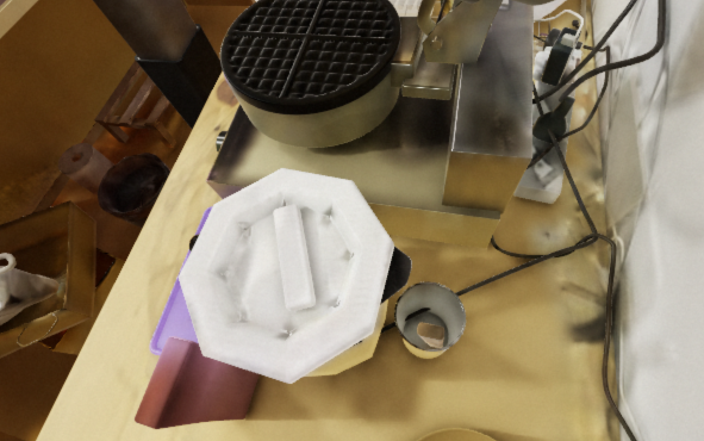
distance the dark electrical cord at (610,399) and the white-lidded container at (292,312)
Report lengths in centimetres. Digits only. 31.0
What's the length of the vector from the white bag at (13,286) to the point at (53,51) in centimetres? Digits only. 133.2
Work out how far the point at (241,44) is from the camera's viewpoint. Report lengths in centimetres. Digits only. 38.2
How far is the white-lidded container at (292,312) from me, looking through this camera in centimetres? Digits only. 23.1
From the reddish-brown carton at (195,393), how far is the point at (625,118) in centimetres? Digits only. 52.2
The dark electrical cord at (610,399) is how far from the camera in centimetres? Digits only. 33.5
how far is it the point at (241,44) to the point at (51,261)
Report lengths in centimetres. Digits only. 127.9
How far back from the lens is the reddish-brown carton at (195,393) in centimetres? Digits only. 30.2
